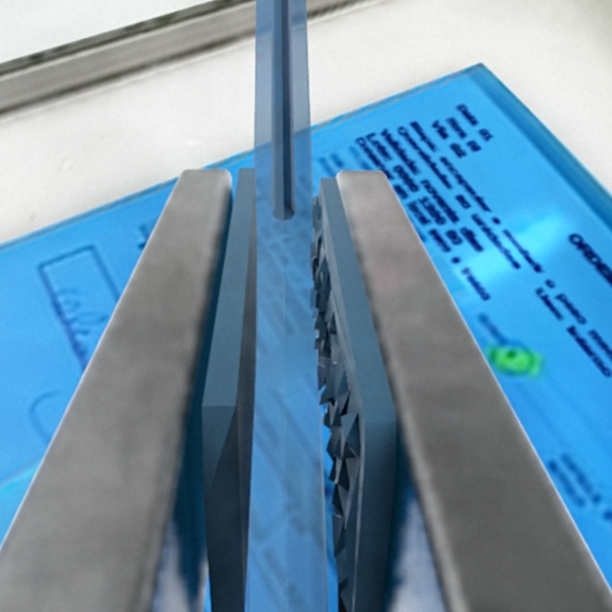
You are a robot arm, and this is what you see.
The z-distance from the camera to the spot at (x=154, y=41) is 23.2 cm.
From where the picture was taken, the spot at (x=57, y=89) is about 22.7 cm away.
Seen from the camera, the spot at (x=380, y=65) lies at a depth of 24.4 cm.
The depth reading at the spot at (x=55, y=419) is 16.0 cm.
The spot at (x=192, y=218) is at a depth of 7.5 cm.
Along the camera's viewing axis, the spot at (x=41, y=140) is 22.1 cm out.
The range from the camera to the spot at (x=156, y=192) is 19.5 cm.
